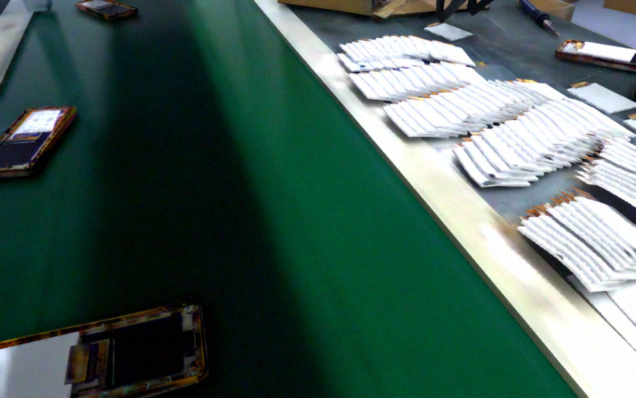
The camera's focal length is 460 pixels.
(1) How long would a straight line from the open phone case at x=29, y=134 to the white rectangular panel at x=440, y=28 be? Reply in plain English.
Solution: The distance separating the open phone case at x=29, y=134 and the white rectangular panel at x=440, y=28 is roughly 544 mm.
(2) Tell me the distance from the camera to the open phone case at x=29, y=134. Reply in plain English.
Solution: The open phone case at x=29, y=134 is at a depth of 450 mm.
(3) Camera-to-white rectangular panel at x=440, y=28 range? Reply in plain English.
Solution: The camera depth at the white rectangular panel at x=440, y=28 is 666 mm.
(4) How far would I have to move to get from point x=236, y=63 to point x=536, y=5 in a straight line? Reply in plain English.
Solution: Going straight from point x=236, y=63 to point x=536, y=5 covers 1092 mm.
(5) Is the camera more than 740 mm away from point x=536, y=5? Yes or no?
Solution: Yes.
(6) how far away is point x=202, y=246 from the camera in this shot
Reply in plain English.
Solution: The camera is separated from point x=202, y=246 by 334 mm.
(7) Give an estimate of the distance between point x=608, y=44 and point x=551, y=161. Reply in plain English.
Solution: The straight-line distance between point x=608, y=44 and point x=551, y=161 is 349 mm.
